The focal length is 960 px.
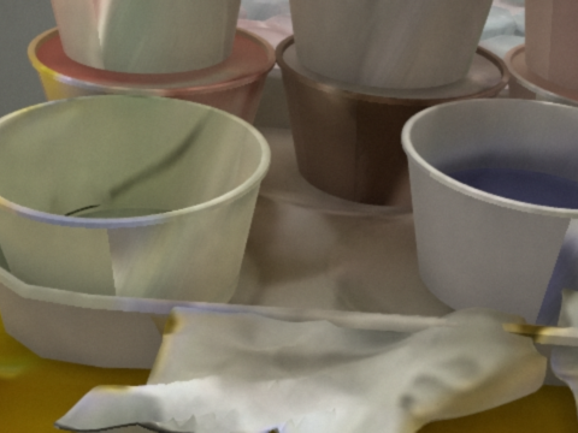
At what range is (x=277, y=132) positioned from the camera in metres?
0.337

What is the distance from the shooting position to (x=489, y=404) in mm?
192

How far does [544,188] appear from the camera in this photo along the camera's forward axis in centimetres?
26.4

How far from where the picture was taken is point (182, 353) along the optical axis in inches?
7.64

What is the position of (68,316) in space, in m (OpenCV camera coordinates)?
(-0.048, 0.022, 0.210)

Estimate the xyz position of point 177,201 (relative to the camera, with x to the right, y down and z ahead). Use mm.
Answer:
(-30, -4, 265)

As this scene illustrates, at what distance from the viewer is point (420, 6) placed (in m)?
0.256

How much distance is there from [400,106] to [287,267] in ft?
0.181

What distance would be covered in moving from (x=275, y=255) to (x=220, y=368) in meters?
0.074

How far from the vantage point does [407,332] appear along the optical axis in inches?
8.13

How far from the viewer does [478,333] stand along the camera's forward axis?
200mm

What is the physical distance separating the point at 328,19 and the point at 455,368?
0.113m

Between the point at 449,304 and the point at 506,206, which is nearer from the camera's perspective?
the point at 506,206

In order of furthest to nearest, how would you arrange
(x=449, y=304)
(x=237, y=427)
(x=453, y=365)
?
(x=449, y=304), (x=453, y=365), (x=237, y=427)

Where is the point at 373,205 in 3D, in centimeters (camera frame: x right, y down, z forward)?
(2.6, -0.3, 29.0)

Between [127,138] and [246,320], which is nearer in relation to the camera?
[246,320]

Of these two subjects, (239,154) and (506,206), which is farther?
(239,154)

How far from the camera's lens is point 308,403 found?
188mm

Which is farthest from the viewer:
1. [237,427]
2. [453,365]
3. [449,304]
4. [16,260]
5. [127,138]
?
[127,138]

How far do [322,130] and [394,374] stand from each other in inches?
4.13

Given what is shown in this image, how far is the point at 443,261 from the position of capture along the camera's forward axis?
234 millimetres

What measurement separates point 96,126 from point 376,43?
79mm
